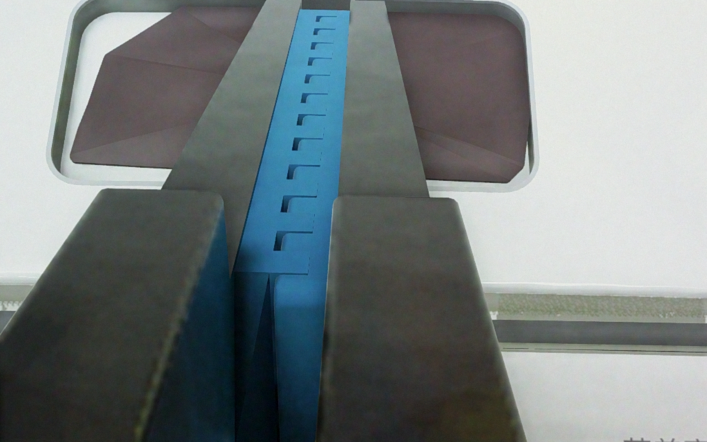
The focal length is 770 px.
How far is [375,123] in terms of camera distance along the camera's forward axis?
5.5 cm

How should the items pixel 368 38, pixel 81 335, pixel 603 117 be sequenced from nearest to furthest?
pixel 81 335 → pixel 368 38 → pixel 603 117

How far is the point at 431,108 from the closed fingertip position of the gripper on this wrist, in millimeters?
16

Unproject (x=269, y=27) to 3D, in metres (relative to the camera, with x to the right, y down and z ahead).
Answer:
(-0.008, -0.018, 0.073)

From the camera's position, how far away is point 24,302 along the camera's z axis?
29 mm

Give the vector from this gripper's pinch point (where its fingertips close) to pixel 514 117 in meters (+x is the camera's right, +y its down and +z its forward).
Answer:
(0.023, 0.003, 0.010)

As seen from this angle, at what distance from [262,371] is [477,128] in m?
0.058

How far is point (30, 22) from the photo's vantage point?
0.312 ft

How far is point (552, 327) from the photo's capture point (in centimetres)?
14.4

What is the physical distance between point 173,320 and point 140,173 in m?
0.068

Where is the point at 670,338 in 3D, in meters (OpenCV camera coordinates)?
(0.059, 0.022, 0.144)

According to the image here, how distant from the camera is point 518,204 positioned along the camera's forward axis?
87 mm

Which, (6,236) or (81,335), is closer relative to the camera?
(81,335)

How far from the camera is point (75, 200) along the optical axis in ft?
0.284

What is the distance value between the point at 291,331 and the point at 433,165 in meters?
0.055

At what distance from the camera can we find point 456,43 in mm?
98

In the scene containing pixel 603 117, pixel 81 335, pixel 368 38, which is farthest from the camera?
pixel 603 117

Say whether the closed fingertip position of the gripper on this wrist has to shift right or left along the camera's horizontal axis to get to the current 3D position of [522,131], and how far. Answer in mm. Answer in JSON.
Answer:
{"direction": "right", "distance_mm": 24}

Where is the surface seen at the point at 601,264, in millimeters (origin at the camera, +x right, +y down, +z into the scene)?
(27, 5, 85)

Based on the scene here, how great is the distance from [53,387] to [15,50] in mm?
80

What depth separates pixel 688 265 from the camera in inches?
3.35

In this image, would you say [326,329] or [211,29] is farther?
[211,29]

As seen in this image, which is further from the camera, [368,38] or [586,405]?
[586,405]

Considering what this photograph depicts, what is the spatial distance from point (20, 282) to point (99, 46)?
0.032 m

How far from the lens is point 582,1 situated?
0.317ft
